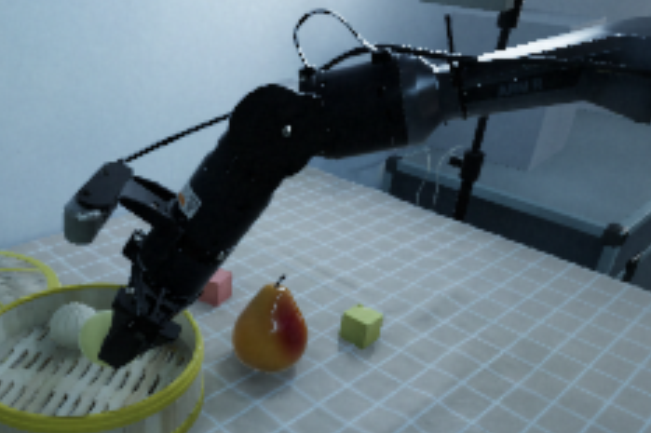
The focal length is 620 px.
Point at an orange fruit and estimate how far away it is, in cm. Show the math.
Location: (275, 345)
Edges: (251, 296), (286, 371)
Apparent size = sqrt((286 - 251)**2 + (371 - 296)**2) = 83 px
Actual size ~ 8.5 cm
Distance from the camera = focal length * actual size / apparent size = 620 * 8.5 / 83 = 63.5 cm
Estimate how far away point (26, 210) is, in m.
0.872
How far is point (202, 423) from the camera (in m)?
0.587
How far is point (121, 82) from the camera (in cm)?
89.1
